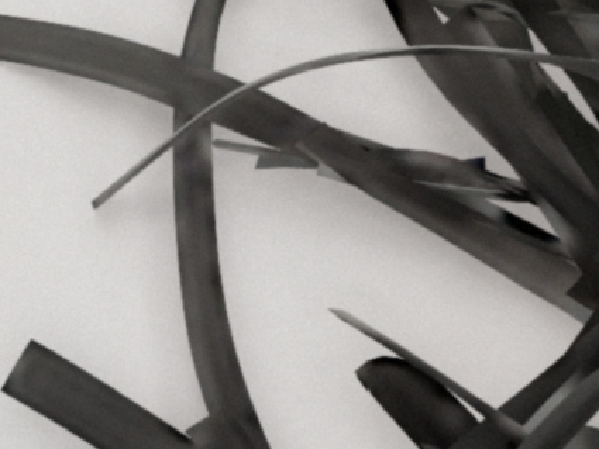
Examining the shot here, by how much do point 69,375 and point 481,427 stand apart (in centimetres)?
6.4

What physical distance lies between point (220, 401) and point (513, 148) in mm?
59

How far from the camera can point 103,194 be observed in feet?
1.956

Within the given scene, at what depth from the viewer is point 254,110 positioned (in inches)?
23.48

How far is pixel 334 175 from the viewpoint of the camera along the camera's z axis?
0.591m

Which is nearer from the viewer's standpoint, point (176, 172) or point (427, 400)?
point (427, 400)

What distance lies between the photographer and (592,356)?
53.7 centimetres

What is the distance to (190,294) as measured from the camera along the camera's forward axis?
1.914 feet

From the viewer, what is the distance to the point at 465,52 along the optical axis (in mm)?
560

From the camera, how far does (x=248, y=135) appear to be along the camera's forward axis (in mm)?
595

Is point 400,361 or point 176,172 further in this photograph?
point 176,172

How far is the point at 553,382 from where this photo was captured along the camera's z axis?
54.1cm

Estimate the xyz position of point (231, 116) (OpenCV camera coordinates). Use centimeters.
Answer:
(-1.0, -1.7, 59.7)

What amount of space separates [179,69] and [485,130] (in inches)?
2.03

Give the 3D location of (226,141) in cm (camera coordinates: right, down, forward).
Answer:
(-1.1, -1.3, 60.0)

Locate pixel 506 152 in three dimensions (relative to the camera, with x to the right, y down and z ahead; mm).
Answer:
(31, -11, 581)

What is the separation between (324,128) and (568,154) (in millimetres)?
37

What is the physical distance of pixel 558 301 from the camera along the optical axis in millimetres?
583

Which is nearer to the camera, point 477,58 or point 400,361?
point 400,361

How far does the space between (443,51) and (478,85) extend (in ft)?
0.099
